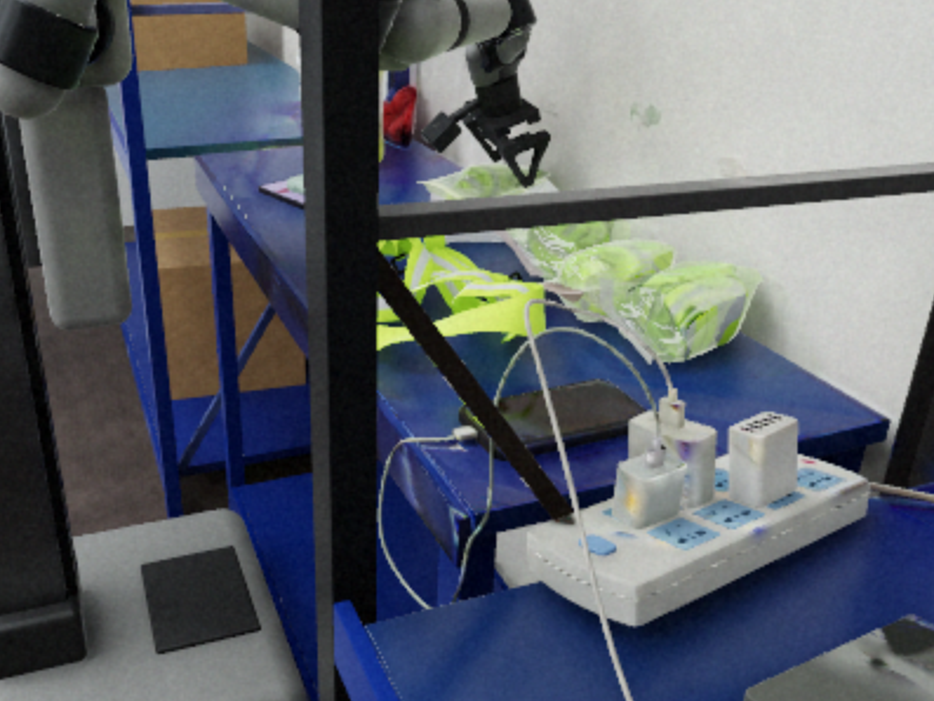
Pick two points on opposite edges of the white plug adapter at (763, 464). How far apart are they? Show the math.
Physical size ≈ 6.5 cm
Edge pixels: (763, 412), (763, 507)
Size in pixels = 507 − 412 = 95 px
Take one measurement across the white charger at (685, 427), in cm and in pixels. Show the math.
Physical size ≈ 8.1 cm
Edge pixels: (674, 388), (708, 501)
Size in pixels = √((708 − 674)² + (501 − 388)²) = 118 px
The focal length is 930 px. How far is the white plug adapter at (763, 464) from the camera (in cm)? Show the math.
Depth = focal length × physical size / size in pixels = 930 × 6.5 / 95 = 63.6 cm
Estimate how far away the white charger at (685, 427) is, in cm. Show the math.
Depth = focal length × physical size / size in pixels = 930 × 8.1 / 118 = 63.8 cm
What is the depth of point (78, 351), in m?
2.625
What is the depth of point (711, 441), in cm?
62.1
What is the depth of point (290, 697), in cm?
123.5
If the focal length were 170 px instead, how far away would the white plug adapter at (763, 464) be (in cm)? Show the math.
Depth = focal length × physical size / size in pixels = 170 × 6.5 / 95 = 11.6 cm
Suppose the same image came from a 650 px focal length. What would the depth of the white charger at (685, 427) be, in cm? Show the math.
Depth = focal length × physical size / size in pixels = 650 × 8.1 / 118 = 44.6 cm
